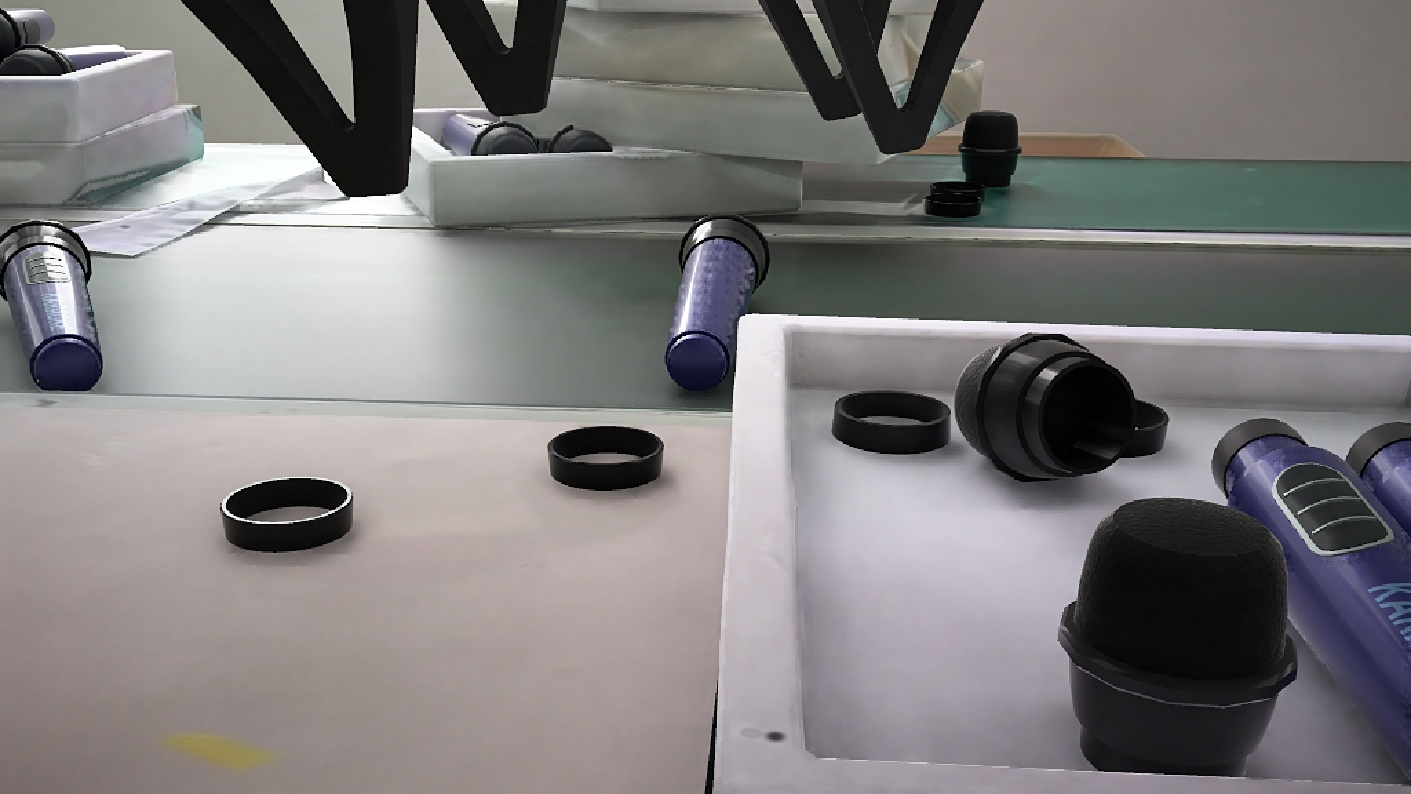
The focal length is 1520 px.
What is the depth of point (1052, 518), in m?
0.486
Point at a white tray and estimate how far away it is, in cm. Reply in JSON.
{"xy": [43, 168], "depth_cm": 109.9}
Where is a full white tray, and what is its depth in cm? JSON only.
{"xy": [109, 87], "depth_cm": 115.3}
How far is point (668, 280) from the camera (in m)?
0.921
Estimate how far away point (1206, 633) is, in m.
0.318
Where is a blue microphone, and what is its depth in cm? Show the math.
Location: (33, 252)
Edges: (11, 311), (90, 301)
Size in the image = √((90 - 11)² + (311 - 301)²) = 80 px
Real size ≈ 3.8 cm
Distance = focal length × real size / size in the image = 1520 × 3.8 / 80 = 72.2 cm
